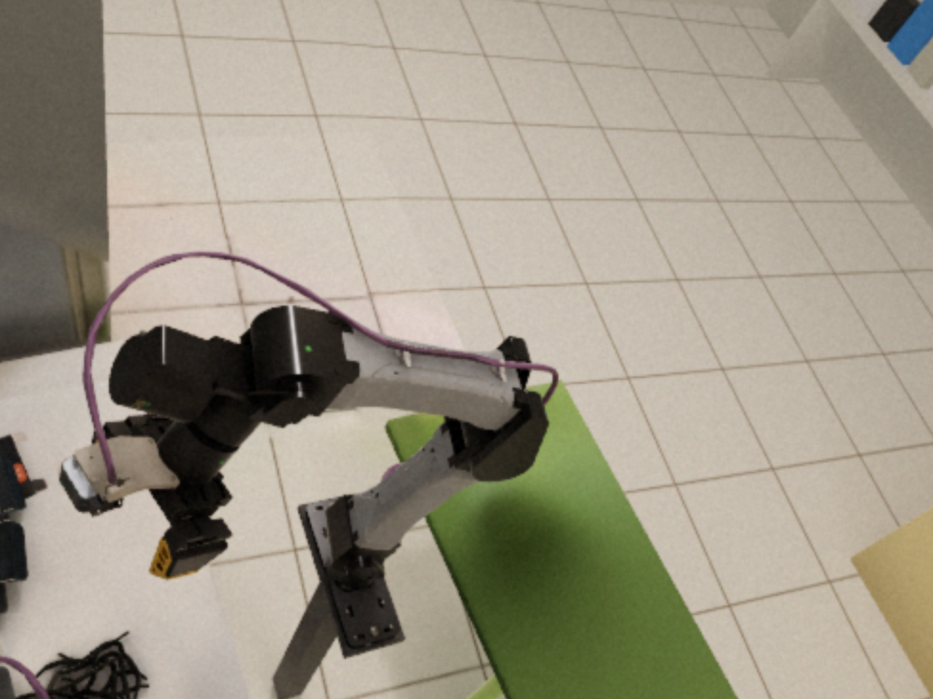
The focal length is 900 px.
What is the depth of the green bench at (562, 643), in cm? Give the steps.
Actual size ≈ 40.4 cm
Opposite edges: (466, 697), (674, 582)
Size in pixels = √((674 - 466)² + (697 - 582)²) = 238 px
Depth = focal length × actual size / size in pixels = 900 × 40.4 / 238 = 152.8 cm
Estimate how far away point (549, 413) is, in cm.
162.2
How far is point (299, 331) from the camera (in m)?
0.708
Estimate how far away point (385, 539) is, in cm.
101.4
